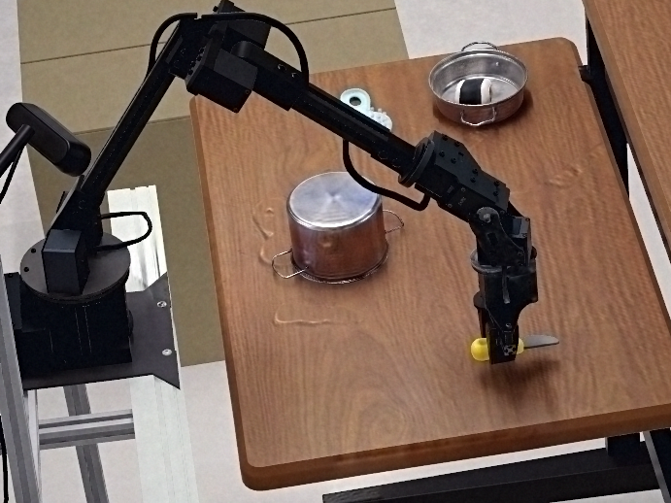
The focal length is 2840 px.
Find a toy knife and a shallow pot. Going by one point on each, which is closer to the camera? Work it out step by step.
Toy knife: pixel (534, 341), depth ≈ 256.6 cm
Shallow pot: pixel (472, 61), depth ≈ 293.9 cm
Compare the depths: 256.6 < 293.9
Answer: toy knife
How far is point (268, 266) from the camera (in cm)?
272.9
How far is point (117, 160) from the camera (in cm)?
247.5
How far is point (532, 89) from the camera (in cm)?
292.4
